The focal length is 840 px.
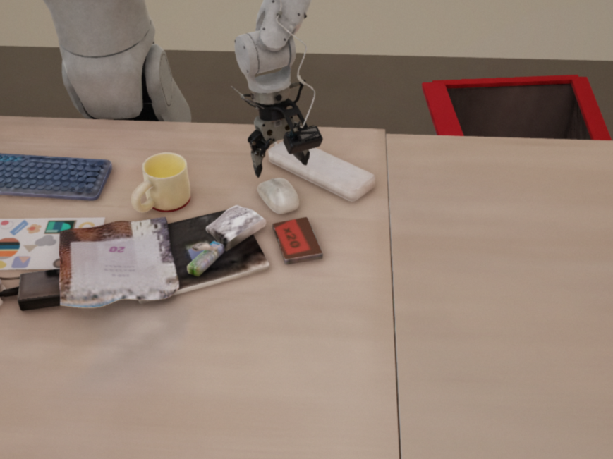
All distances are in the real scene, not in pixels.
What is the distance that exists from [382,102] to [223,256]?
198.1cm

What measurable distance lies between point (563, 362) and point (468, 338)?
0.162m

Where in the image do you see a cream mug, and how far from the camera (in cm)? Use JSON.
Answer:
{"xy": [172, 194], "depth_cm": 171.2}

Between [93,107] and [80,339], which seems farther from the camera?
[93,107]

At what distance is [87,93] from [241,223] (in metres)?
0.608

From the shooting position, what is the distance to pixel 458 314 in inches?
59.75

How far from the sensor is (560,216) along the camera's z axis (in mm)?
1727

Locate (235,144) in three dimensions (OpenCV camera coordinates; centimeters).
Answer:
(-16.3, -19.5, 192.6)

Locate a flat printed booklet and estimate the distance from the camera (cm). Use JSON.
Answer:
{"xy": [144, 273], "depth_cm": 156.7}

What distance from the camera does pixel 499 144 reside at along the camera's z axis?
192.4 centimetres

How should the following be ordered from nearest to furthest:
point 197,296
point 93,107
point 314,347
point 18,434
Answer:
point 18,434, point 314,347, point 197,296, point 93,107

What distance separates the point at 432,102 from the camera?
2.459 meters

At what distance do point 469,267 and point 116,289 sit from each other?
2.184 ft

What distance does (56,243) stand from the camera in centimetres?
166.4

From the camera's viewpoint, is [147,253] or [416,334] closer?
[416,334]

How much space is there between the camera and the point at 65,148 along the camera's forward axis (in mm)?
1917

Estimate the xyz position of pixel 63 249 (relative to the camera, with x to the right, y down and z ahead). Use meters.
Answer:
(-0.467, 0.038, 1.604)

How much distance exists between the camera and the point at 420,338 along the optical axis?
1.474 m

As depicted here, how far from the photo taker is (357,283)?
158.0cm

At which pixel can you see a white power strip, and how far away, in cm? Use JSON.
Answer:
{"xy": [357, 179], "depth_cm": 177.4}
